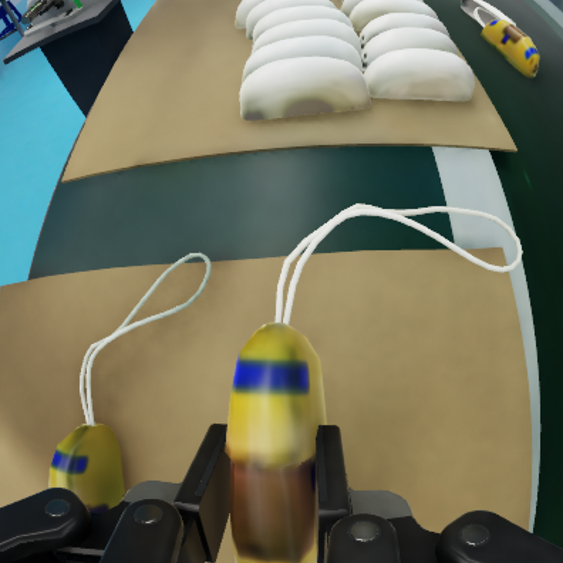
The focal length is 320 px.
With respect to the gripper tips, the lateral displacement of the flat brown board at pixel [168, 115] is 10 cm to the left.
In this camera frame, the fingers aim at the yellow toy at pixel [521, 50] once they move up.
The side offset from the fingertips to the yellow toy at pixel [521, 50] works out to 26 cm to the right.
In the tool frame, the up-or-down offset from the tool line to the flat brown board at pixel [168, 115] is 17 cm up.
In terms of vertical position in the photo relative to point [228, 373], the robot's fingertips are further down.
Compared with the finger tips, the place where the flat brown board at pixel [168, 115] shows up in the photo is higher.
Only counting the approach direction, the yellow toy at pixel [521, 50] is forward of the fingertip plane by 19 cm.
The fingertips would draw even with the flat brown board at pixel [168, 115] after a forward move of 14 cm.
